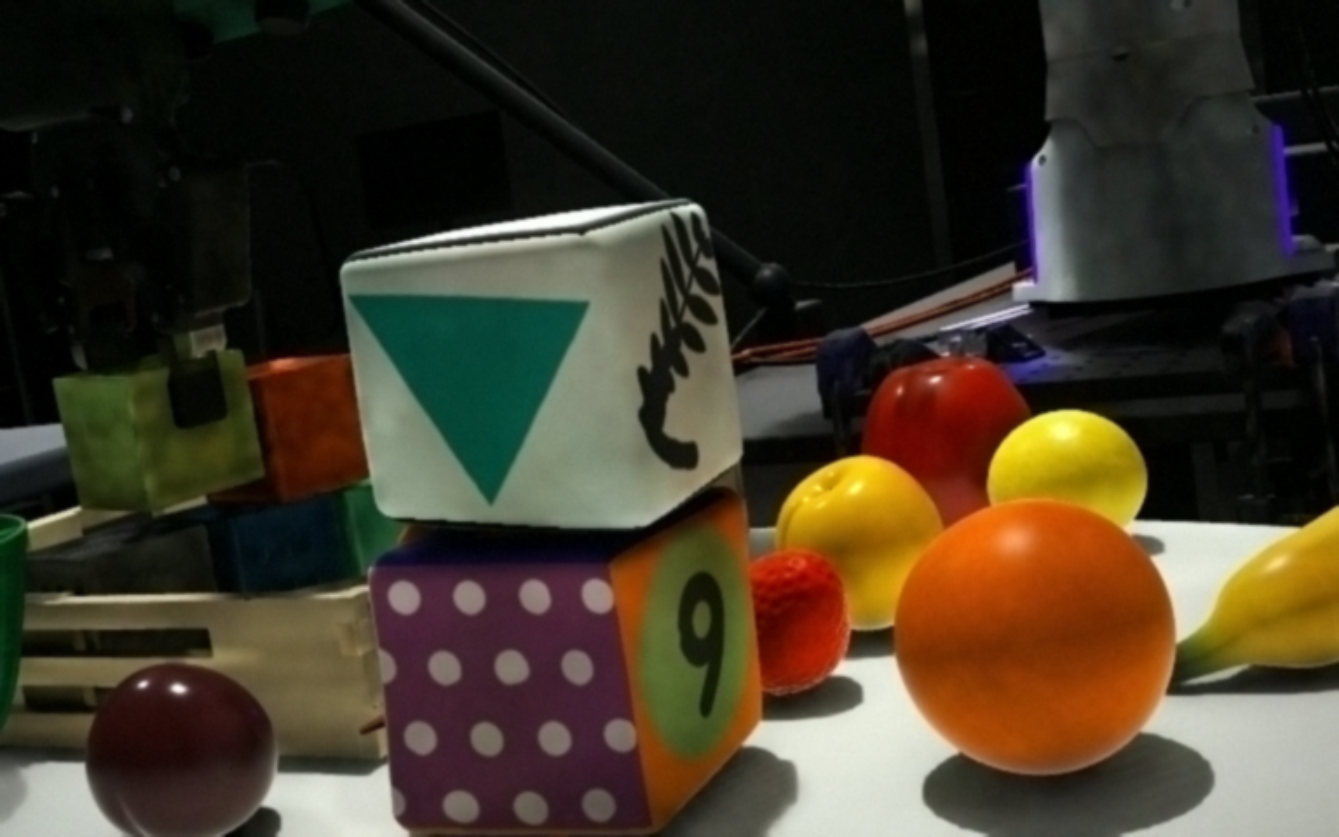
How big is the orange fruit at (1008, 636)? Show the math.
Actual span ≈ 6.9 cm
Endpoints: (894, 636), (1176, 636)
Span in the image = 1176 - 894 = 282 px
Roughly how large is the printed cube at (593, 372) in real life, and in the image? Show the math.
Actual span ≈ 10.3 cm
Endpoints: (357, 406), (730, 353)
Span in the image = √((730 - 357)² + (406 - 353)²) = 377 px
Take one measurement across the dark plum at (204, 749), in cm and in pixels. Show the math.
Actual span ≈ 5.2 cm
Endpoints: (85, 749), (277, 749)
Span in the image = 277 - 85 = 192 px
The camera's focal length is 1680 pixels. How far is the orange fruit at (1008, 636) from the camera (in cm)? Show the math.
Depth = focal length × actual span / span in the image = 1680 × 6.9 / 282 = 41.1 cm
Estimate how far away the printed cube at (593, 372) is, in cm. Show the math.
Depth = focal length × actual span / span in the image = 1680 × 10.3 / 377 = 45.9 cm
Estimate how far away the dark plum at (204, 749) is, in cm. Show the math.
Depth = focal length × actual span / span in the image = 1680 × 5.2 / 192 = 45.5 cm
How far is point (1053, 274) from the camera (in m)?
1.002
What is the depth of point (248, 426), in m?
0.678
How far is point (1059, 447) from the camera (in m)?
0.634
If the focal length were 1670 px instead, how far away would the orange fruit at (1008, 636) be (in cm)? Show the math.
Depth = focal length × actual span / span in the image = 1670 × 6.9 / 282 = 40.9 cm
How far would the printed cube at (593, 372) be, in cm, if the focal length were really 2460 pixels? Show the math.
Depth = focal length × actual span / span in the image = 2460 × 10.3 / 377 = 67.2 cm
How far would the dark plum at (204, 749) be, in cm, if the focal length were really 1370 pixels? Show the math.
Depth = focal length × actual span / span in the image = 1370 × 5.2 / 192 = 37.1 cm
